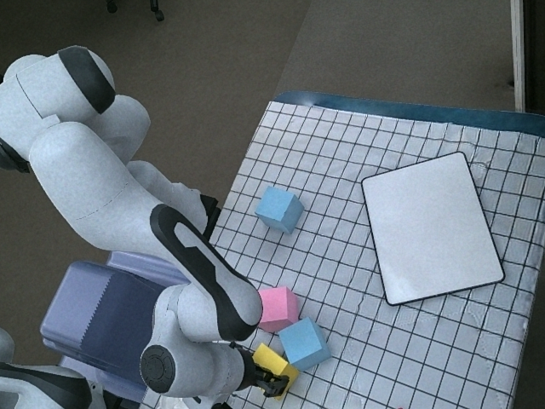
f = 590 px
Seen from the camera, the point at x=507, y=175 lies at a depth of 1.21 m.
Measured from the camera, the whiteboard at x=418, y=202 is 1.25 m away.
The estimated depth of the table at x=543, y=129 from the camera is 1.23 m.
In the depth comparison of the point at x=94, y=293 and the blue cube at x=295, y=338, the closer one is the blue cube at x=295, y=338.
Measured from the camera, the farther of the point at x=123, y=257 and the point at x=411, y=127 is the point at x=123, y=257.
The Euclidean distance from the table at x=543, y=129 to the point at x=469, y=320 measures 0.43 m.
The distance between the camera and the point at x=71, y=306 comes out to 1.43 m.
